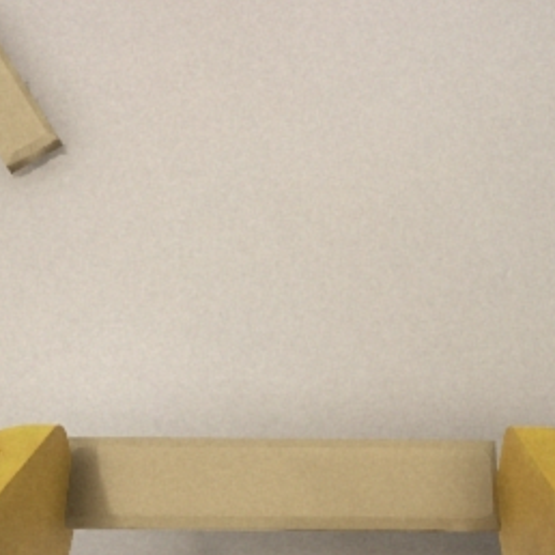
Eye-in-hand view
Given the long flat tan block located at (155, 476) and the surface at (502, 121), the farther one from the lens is the surface at (502, 121).
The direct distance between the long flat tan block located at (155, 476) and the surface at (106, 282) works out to 5.6cm.
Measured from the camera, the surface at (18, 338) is 15.2cm away.
